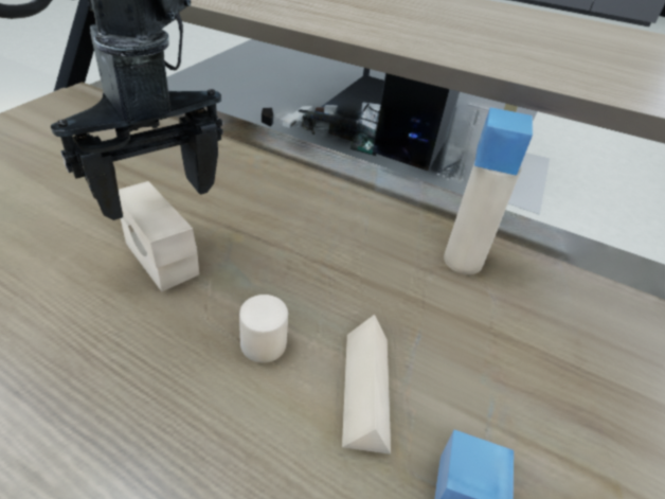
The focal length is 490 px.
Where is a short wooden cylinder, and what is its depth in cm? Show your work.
Position in the image: (264, 345)
Edge pixels: (263, 294), (263, 362)
Apparent span = 362 - 294 = 68 px
Actual span ~ 4.1 cm
Distance = focal length * actual span / apparent span = 490 * 4.1 / 68 = 29.5 cm
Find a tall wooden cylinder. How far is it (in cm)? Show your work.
Position in the image: (480, 196)
Edge pixels: (459, 207), (499, 223)
Apparent span = sqrt((499 - 459)**2 + (223 - 207)**2) = 43 px
Actual span ~ 2.9 cm
Distance = focal length * actual span / apparent span = 490 * 2.9 / 43 = 33.0 cm
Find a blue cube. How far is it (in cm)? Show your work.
Position in the image: (507, 131)
Edge pixels: (498, 171), (511, 111)
Apparent span = sqrt((511 - 498)**2 + (171 - 111)**2) = 61 px
Actual span ~ 4.0 cm
Distance = focal length * actual span / apparent span = 490 * 4.0 / 61 = 32.1 cm
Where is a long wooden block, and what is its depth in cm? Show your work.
Position in the image: (163, 245)
Edge pixels: (136, 234), (176, 210)
Apparent span = sqrt((176 - 136)**2 + (234 - 210)**2) = 47 px
Actual span ~ 3.1 cm
Distance = focal length * actual span / apparent span = 490 * 3.1 / 47 = 32.3 cm
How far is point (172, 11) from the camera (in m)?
0.27
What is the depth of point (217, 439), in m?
0.26
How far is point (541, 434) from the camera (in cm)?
27.4
